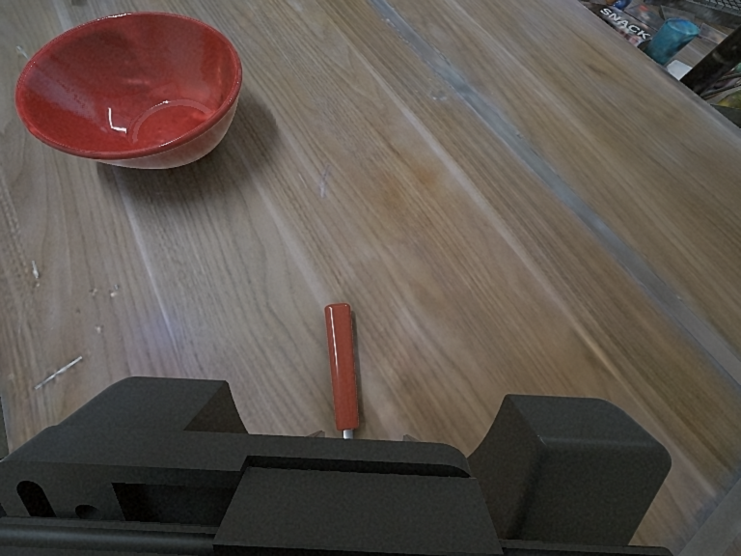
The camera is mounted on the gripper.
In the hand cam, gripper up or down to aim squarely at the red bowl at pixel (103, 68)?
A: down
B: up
B
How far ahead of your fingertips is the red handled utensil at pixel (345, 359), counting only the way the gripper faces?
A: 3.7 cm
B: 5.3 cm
B
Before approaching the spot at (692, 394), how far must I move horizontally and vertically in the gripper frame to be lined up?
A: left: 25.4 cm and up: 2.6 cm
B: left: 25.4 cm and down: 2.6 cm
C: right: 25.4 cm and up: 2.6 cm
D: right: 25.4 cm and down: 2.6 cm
D
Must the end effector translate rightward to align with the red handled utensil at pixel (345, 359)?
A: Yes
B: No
B
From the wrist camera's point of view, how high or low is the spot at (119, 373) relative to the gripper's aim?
Up: 0.3 cm.
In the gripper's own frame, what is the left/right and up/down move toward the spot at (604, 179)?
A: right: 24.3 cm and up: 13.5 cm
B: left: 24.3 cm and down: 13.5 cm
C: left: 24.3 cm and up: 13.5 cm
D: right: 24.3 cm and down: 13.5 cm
A
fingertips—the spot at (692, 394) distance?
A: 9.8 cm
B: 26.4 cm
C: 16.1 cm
B
